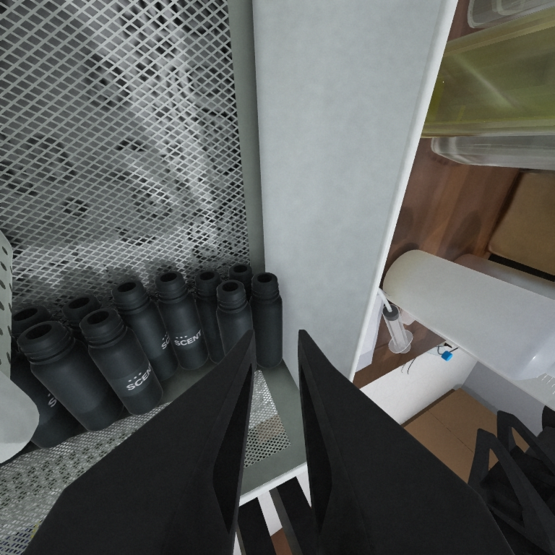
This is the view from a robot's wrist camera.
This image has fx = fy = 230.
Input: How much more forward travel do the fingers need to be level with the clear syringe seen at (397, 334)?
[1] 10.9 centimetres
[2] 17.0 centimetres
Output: 2
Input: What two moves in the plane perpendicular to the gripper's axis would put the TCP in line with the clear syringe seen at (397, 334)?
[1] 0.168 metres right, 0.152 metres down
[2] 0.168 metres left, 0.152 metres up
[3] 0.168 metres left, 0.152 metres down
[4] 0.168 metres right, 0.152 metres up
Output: 1
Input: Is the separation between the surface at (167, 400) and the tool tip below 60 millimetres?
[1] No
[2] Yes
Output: 1
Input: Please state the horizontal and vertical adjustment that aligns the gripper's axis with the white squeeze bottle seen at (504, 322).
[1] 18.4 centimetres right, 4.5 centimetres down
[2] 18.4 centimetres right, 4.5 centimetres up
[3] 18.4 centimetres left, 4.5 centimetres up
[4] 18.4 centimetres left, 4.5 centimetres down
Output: 1
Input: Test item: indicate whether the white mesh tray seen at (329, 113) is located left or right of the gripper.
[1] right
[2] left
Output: 1
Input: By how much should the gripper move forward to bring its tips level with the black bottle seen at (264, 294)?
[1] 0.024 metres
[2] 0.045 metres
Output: 2
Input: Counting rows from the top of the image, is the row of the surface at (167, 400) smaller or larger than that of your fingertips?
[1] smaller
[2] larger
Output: 2
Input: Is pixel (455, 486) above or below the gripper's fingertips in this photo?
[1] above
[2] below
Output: 2
